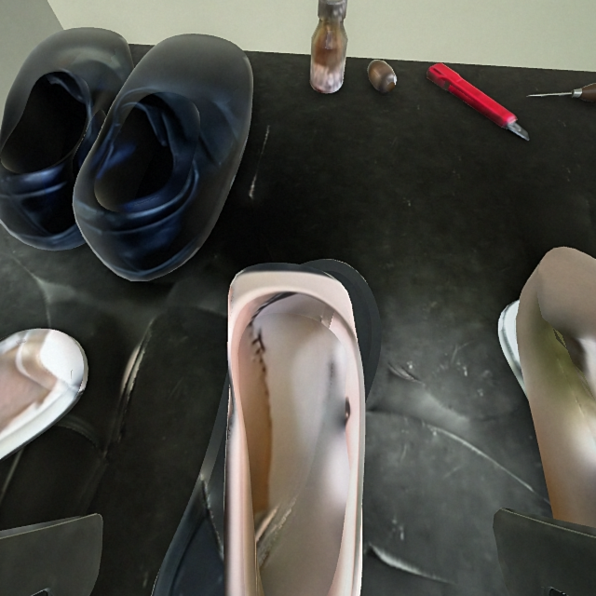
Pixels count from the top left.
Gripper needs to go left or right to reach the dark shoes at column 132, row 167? Left
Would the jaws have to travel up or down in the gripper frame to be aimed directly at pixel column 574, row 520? Down
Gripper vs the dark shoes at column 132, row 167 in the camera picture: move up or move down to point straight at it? Up
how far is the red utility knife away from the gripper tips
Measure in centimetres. Roughly 41.5 cm
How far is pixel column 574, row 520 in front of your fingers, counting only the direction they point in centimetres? Roughly 9.9 cm
